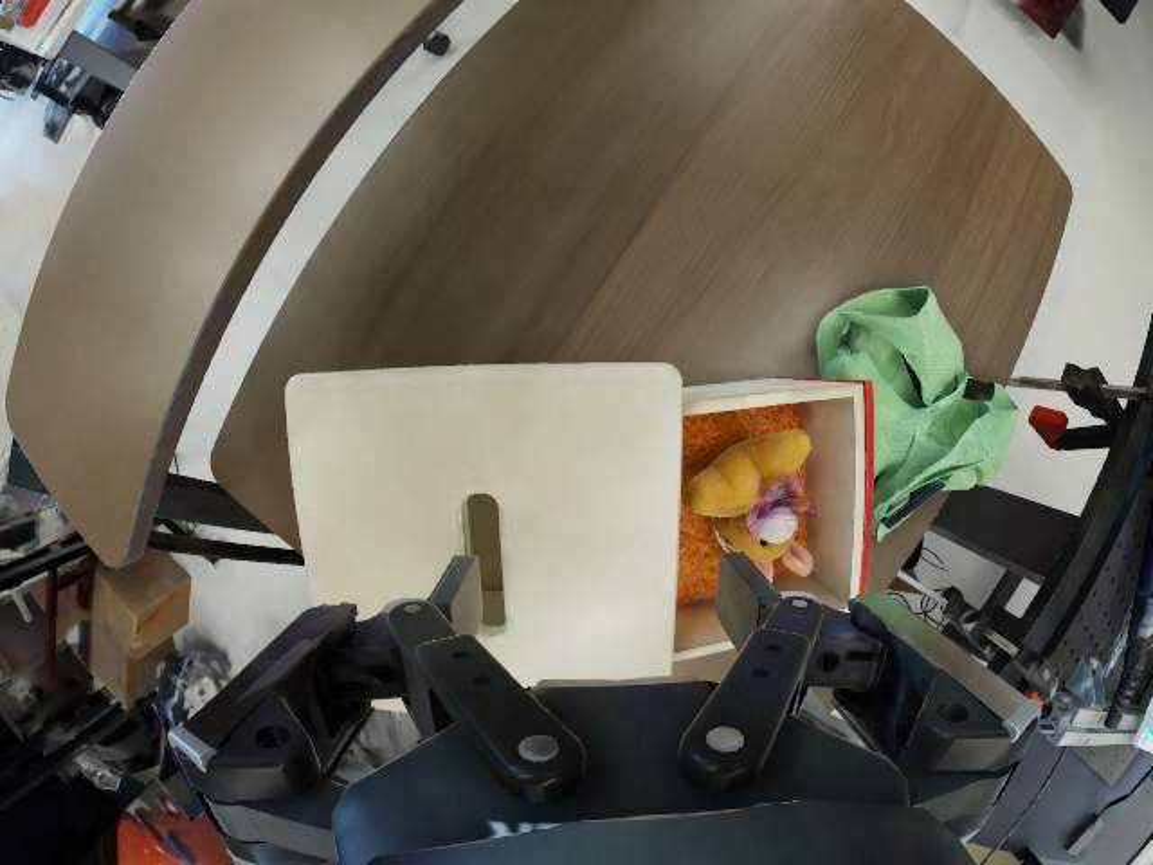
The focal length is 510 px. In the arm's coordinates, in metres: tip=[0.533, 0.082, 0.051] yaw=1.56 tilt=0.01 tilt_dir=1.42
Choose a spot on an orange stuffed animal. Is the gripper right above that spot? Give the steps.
Orange stuffed animal: at (764, 467)
Where the gripper would land: (596, 551)
Gap right in the image: about 0.072 m
Gap up in the image: about 0.026 m
Image right, in the arm's axes = (cos(yaw), sin(yaw)) = (cos(1.56), sin(1.56)) = (0.011, 1.000)
Image up, in the arm's axes = (-sin(yaw), cos(yaw)) = (-1.000, 0.011)
Move = gap right * image right + gap up * image up = 0.072 * (0.011, 1.000) + 0.026 * (-1.000, 0.011) = (-0.025, 0.072) m
Target = tip + move = (0.533, 0.082) + (-0.025, 0.072) = (0.508, 0.154) m
Distance to move = sqrt((-0.025)^2 + 0.072^2) = 0.076 m
Lined up (within 0.02 m)? 0.076 >= 0.02, so no
